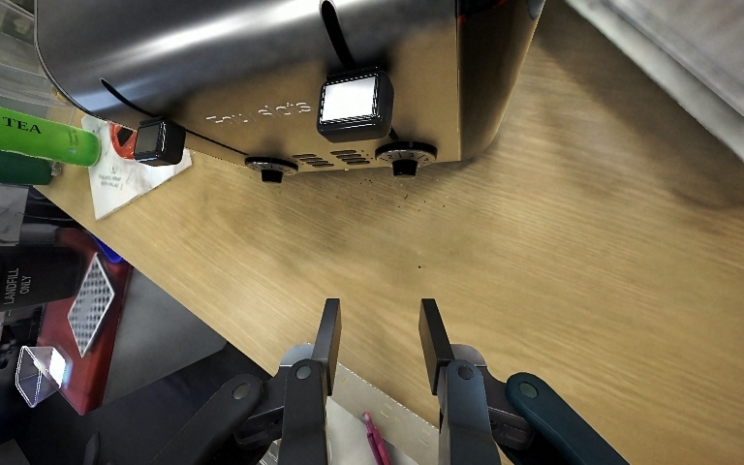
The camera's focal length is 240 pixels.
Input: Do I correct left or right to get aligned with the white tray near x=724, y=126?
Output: right
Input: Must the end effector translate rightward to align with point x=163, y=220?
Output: No.
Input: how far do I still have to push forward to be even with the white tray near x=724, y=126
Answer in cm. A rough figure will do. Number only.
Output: 6
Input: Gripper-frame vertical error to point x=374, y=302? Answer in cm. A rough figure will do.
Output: down 8
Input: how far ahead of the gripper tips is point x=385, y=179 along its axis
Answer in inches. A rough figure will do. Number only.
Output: 6
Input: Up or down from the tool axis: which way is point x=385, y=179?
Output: up
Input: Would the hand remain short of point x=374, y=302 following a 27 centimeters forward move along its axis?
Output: No.
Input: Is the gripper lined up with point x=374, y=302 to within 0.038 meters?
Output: No.
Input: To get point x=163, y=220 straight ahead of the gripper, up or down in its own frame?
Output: down
